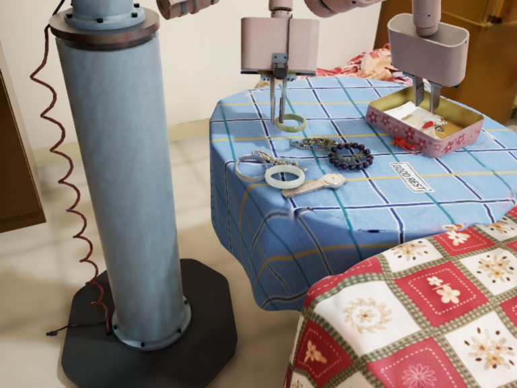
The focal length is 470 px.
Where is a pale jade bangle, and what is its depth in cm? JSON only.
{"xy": [279, 168], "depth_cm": 87.4}
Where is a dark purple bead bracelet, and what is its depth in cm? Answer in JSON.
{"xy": [330, 155], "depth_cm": 91.0}
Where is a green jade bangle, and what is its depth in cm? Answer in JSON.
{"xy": [295, 118], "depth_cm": 95.2}
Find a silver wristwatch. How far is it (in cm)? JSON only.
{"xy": [333, 178], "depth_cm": 84.3}
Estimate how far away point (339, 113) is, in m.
1.090
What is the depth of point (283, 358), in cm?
124.7
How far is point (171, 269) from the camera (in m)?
1.114
